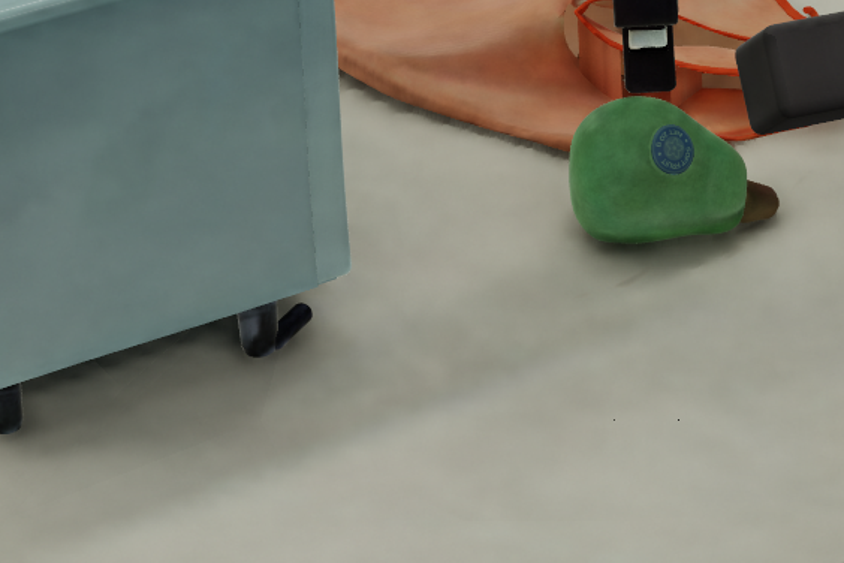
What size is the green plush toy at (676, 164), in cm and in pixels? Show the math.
Physical size ≈ 7.9 cm
Endpoints: (568, 178), (740, 156)
Apparent size = √((740 - 568)² + (178 - 156)²) = 173 px
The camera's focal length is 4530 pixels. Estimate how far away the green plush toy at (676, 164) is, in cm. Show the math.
Distance = focal length × physical size / apparent size = 4530 × 7.9 / 173 = 206.9 cm
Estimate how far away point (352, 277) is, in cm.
203.1
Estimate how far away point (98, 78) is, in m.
1.86
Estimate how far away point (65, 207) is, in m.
1.88
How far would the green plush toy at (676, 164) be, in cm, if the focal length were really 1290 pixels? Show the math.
Distance = focal length × physical size / apparent size = 1290 × 7.9 / 173 = 58.9 cm
